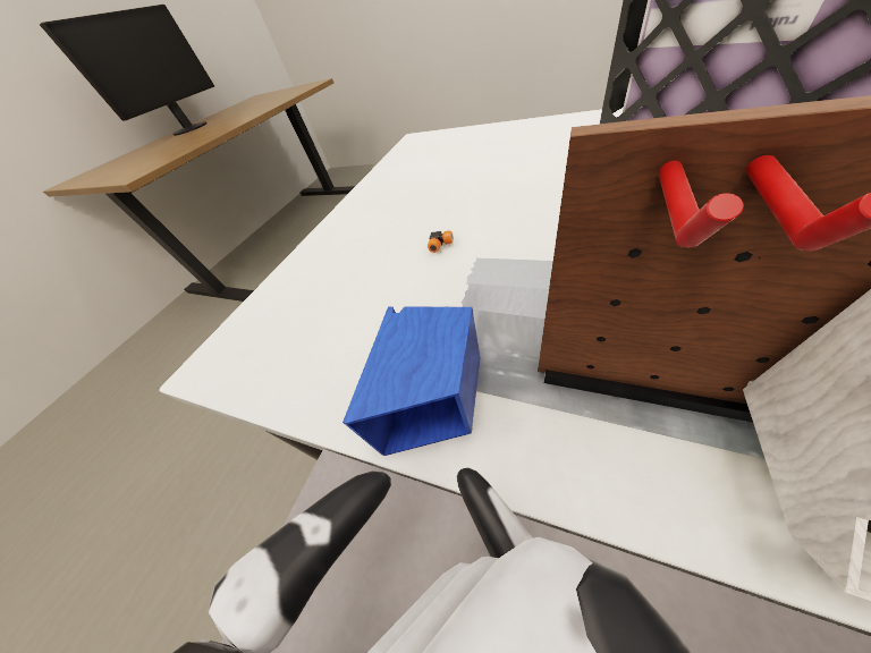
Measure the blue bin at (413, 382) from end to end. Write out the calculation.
Real size ≈ 11.6 cm
Endpoints: (404, 451), (421, 306)
Apparent size = √((421 − 404)² + (451 − 306)²) = 146 px
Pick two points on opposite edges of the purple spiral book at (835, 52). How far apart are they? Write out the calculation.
Real size ≈ 3.7 cm
Endpoints: (824, 31), (846, 72)
Apparent size = √((846 − 824)² + (72 − 31)²) = 47 px
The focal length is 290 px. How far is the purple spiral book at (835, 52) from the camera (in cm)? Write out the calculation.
Depth = focal length × real size / apparent size = 290 × 3.7 / 47 = 22.8 cm
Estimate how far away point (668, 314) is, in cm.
15.8
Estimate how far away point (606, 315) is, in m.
0.172
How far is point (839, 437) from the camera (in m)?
0.117
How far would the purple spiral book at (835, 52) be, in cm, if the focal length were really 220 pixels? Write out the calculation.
Depth = focal length × real size / apparent size = 220 × 3.7 / 47 = 17.3 cm
